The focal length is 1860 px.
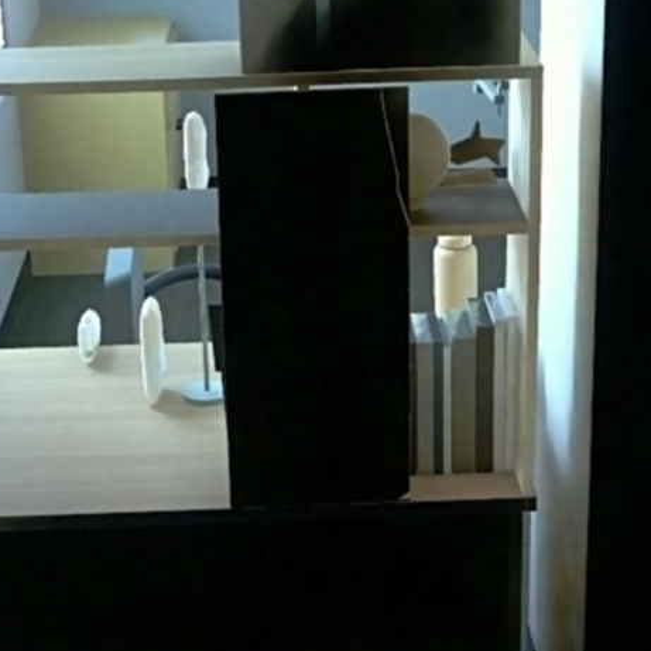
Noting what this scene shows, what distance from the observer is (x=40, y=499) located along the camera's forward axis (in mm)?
3251

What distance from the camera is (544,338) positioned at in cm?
372.9

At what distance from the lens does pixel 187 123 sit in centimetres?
345.5

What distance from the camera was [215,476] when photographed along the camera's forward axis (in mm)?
3321

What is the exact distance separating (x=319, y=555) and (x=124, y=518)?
0.350 m

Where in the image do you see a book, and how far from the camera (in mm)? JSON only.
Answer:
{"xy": [448, 404], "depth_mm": 3259}

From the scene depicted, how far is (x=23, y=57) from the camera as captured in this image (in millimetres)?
3110

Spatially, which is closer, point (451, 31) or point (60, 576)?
point (451, 31)

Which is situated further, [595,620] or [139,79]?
[595,620]

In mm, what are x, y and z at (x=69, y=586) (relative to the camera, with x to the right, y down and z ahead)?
(-451, 460, 3273)

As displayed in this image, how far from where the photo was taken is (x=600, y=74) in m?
2.963

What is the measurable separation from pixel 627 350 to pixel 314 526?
62.5cm

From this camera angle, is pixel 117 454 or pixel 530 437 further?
pixel 117 454

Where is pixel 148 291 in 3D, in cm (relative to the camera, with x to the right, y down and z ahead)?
(-42.3, -8.1, 445.2)

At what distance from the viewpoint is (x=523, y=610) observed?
14.411 feet

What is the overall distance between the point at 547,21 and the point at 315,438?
3.200ft

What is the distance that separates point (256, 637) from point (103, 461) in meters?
0.425

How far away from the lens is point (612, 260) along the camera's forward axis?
305.9 centimetres
